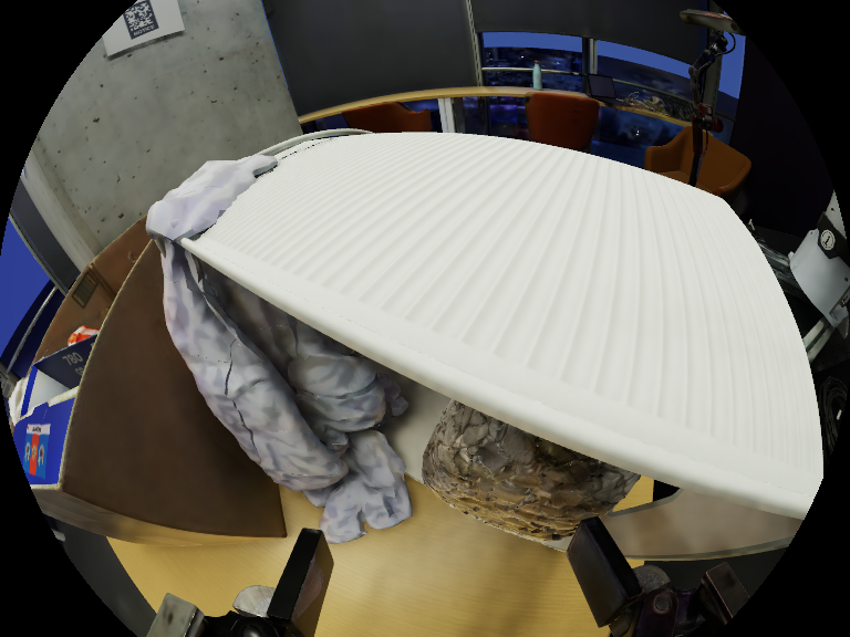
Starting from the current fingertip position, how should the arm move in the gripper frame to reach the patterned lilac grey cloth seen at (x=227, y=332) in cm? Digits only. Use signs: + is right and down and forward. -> (-15.0, -5.0, +9.8)
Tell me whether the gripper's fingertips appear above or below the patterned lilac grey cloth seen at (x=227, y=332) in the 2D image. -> below
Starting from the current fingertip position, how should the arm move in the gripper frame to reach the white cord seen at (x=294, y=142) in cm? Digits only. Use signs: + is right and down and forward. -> (-11.4, -19.6, +13.9)
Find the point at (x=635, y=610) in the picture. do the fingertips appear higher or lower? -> higher
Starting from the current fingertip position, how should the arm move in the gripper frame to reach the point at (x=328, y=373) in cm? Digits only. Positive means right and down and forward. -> (-9.1, -0.4, +14.8)
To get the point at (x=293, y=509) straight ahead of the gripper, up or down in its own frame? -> down
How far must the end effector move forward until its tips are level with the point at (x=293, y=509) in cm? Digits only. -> 15.8
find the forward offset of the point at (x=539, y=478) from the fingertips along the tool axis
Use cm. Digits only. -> 2.6
